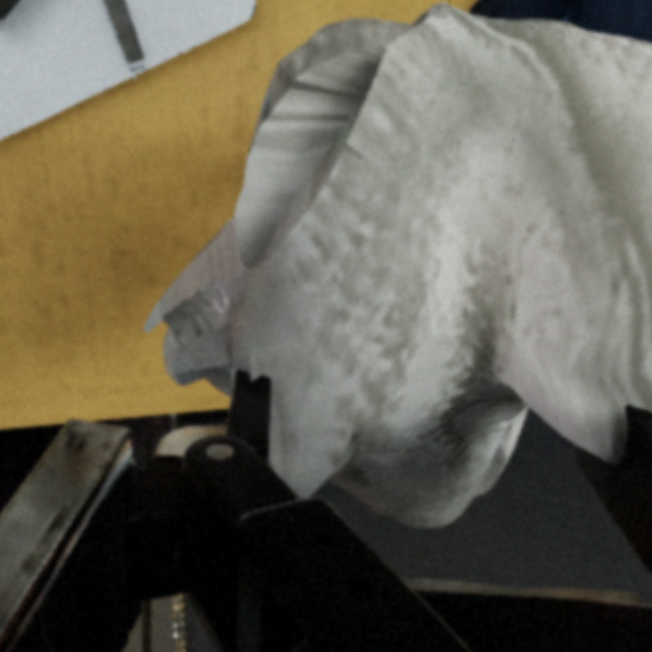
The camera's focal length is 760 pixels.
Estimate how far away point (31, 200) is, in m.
0.493
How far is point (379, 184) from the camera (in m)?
0.140
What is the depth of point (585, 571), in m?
0.504
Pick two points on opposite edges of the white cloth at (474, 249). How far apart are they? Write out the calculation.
Physical span ≈ 11.5 cm
Endpoints: (393, 517), (544, 20)
Span in pixels = √((544 - 393)² + (517 - 20)²) = 519 px
